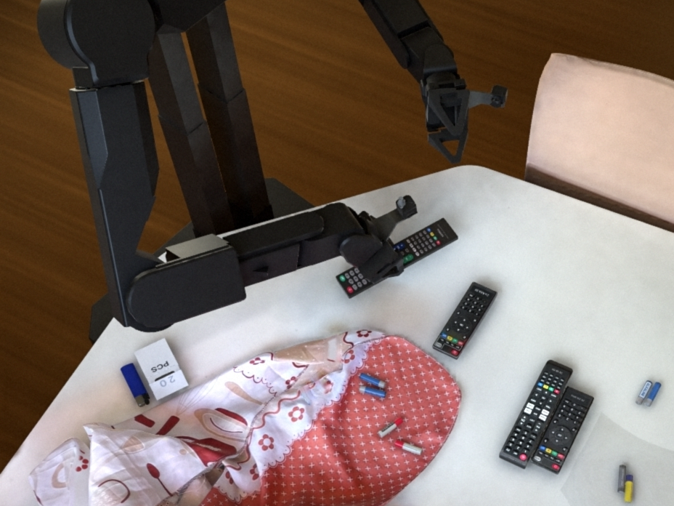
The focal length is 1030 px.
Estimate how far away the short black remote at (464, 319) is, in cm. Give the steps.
Real size ≈ 4.8 cm
Edges: (453, 312), (477, 328)
Size in pixels = √((477 - 453)² + (328 - 312)²) = 29 px
Distance = focal length × real size / size in pixels = 1030 × 4.8 / 29 = 170.5 cm
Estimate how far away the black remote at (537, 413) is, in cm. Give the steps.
Real size ≈ 4.4 cm
Edges: (523, 406), (549, 419)
Size in pixels = √((549 - 523)² + (419 - 406)²) = 29 px
Distance = focal length × real size / size in pixels = 1030 × 4.4 / 29 = 156.3 cm
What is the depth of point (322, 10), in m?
3.199
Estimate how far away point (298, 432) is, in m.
1.600
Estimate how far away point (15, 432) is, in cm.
249.7
